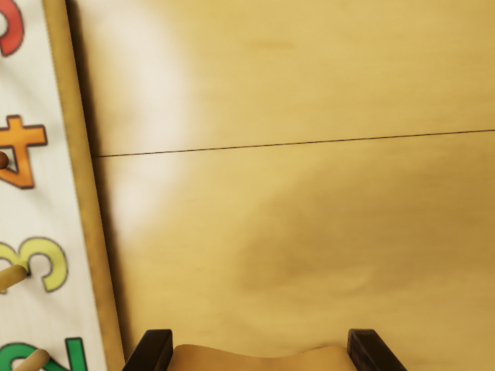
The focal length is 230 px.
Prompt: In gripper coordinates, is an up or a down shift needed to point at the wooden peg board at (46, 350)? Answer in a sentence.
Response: Move the gripper down.

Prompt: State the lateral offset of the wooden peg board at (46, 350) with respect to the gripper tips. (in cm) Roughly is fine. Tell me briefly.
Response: Best guess: 9 cm left.

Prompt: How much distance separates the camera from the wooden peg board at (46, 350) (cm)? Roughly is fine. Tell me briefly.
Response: Roughly 10 cm from the viewpoint.

